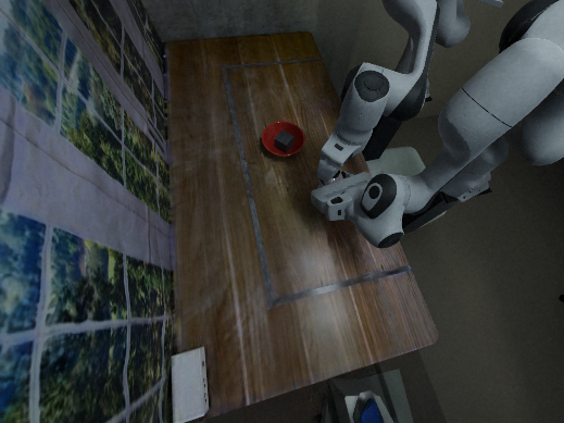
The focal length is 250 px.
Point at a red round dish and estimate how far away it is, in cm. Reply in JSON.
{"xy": [267, 134], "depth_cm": 97.9}
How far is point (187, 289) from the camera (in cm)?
74.3
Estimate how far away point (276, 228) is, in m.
0.850
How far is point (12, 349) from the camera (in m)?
0.250
